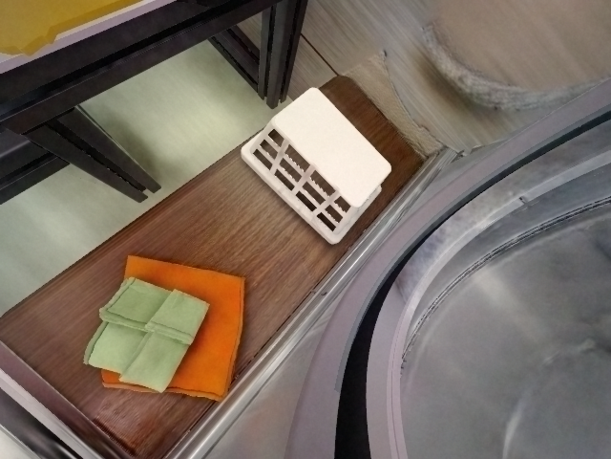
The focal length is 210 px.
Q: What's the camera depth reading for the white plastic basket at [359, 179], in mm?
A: 194 millimeters.
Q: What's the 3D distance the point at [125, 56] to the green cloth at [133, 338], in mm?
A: 222 millimeters.
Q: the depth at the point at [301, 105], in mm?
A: 191 millimeters.
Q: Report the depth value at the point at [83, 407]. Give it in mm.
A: 170 millimeters.
